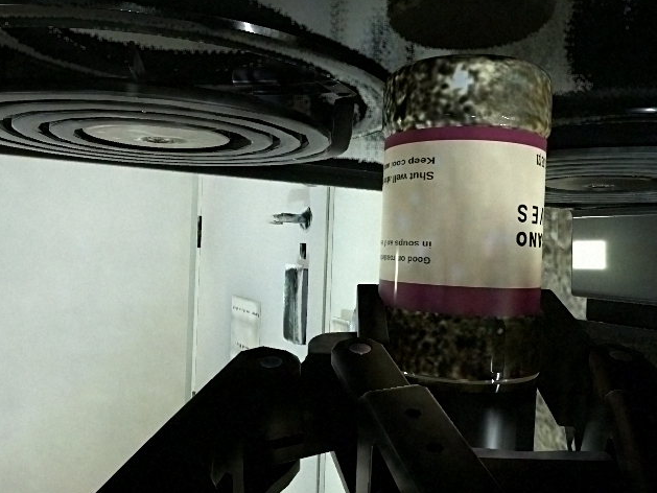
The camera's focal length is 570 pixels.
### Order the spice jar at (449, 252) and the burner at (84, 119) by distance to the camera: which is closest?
the spice jar

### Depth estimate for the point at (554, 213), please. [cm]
67.3 centimeters

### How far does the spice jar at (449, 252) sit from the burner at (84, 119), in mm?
129 millimeters

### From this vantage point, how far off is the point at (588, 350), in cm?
12.9 centimeters

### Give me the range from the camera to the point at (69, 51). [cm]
24.5 centimeters

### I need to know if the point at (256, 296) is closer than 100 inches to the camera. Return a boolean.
true

